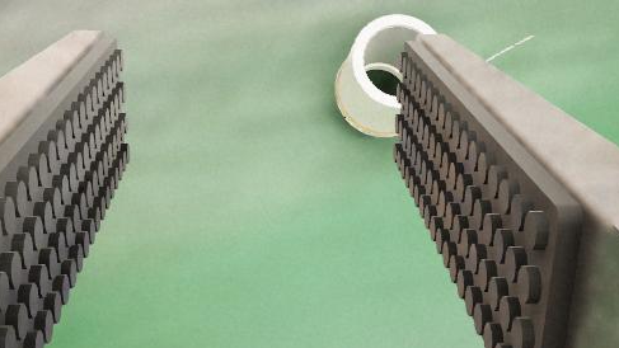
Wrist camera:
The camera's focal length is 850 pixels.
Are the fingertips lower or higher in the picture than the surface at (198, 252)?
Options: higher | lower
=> higher
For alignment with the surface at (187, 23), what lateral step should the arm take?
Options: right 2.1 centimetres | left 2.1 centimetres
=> left 2.1 centimetres
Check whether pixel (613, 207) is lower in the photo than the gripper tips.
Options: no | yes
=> yes
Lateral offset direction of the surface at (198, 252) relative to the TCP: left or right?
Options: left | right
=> left
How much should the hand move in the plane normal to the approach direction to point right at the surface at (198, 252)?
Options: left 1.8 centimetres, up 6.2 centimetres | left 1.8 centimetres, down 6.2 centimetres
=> left 1.8 centimetres, down 6.2 centimetres
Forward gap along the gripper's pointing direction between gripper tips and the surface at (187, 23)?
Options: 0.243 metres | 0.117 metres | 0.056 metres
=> 0.117 metres
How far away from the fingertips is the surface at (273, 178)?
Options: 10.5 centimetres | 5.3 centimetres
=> 10.5 centimetres
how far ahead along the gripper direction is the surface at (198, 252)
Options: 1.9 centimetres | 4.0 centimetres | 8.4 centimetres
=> 8.4 centimetres
